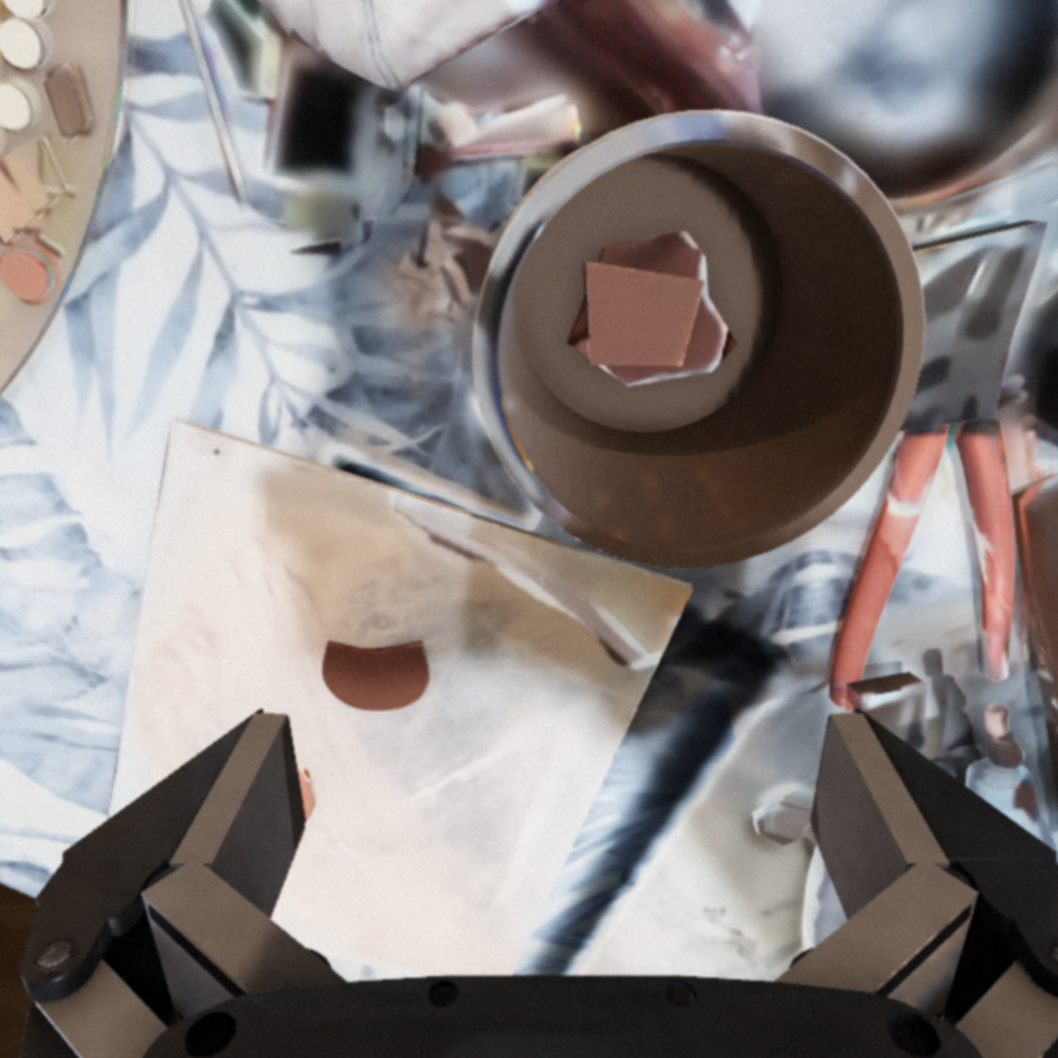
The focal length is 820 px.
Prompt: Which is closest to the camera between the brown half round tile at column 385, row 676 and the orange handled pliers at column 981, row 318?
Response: orange handled pliers

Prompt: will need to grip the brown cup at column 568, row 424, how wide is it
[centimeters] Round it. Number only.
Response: 11

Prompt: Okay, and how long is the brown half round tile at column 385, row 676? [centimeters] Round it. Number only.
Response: 5

